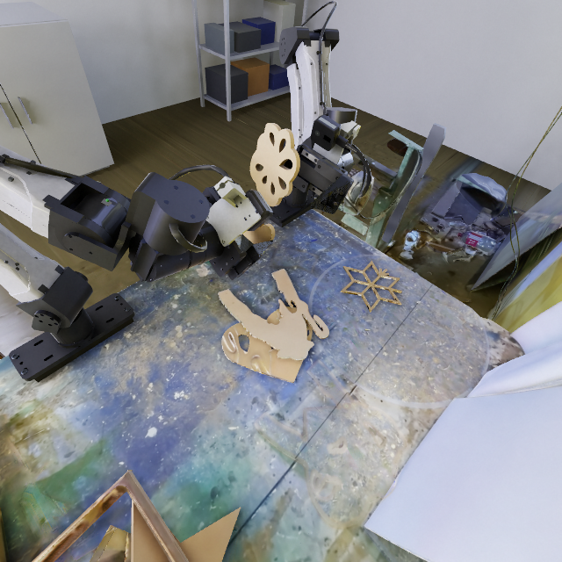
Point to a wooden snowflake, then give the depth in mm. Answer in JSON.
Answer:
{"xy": [371, 263], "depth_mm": 812}

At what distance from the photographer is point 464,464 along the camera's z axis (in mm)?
447

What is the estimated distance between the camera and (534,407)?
44.6cm

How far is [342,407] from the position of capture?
57.4 centimetres

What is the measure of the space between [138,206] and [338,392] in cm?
46.1

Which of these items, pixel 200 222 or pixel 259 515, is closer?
pixel 200 222

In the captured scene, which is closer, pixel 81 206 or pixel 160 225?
pixel 160 225

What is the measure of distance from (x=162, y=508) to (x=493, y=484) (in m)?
0.438

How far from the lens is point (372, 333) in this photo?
26.89 inches

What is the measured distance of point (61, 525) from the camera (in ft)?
1.424

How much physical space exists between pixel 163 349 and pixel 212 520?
29.0 centimetres

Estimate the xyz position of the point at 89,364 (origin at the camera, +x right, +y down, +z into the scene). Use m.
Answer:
(-0.347, 0.152, 0.581)

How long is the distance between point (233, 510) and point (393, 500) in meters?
0.235

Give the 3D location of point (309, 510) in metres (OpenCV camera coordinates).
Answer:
(0.042, 0.337, 0.471)

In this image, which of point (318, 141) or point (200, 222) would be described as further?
point (318, 141)

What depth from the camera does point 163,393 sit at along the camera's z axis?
56.0cm

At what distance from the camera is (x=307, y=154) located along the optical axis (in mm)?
565

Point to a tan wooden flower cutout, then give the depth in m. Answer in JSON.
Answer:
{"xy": [274, 186], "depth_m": 0.468}

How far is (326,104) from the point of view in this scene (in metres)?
0.661
